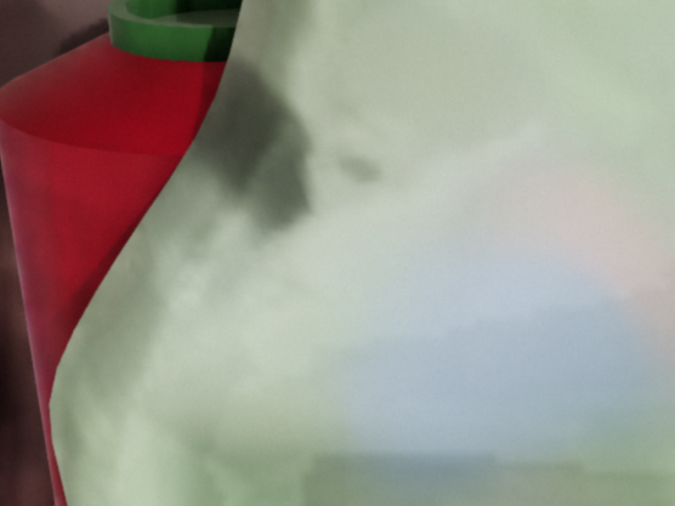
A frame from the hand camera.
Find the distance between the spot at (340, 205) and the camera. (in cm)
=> Its depth is about 17.2cm.
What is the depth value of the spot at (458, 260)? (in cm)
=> That's 17.1cm.
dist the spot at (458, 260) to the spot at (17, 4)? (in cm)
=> Close to 13.1cm.
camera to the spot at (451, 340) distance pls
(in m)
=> It's about 0.172m away.
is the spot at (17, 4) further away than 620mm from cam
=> Nope
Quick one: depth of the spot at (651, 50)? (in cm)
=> About 16.9cm from the camera.
